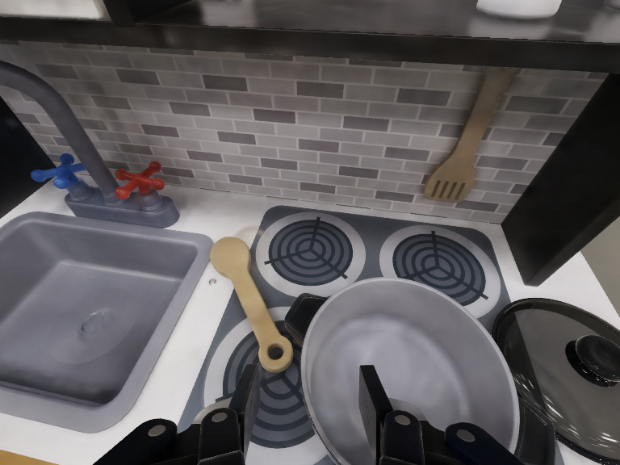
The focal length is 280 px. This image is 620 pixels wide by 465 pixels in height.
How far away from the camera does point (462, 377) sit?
209mm

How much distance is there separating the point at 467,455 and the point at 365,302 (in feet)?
0.476

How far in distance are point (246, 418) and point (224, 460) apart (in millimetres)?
38

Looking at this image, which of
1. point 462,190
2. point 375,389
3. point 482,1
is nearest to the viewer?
point 375,389

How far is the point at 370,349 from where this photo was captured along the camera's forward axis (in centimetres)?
23.2

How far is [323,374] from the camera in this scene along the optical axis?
219 mm

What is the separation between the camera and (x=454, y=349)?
0.212 meters

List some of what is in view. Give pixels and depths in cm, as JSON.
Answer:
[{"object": "faucet", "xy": [73, 131], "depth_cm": 25.9}, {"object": "red tap handle", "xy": [145, 186], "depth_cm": 30.0}, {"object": "wooden spatula", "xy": [449, 172], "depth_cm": 28.3}, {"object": "wooden spoon", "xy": [232, 263], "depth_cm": 28.0}, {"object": "blue tap handle", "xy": [64, 170], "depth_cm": 30.1}]

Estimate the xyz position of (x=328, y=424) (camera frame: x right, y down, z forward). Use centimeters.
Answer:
(1.3, 13.4, 19.7)

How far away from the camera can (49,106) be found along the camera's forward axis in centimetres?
24.0

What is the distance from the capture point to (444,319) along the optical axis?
210 mm

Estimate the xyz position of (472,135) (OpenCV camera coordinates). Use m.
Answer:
(0.145, -0.087, 0.253)

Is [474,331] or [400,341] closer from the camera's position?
[474,331]

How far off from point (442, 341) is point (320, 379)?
100 mm

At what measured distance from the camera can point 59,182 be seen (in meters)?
0.287

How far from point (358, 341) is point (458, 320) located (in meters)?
0.080

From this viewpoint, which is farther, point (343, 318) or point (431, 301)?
point (343, 318)

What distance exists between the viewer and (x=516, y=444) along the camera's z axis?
14.3 centimetres
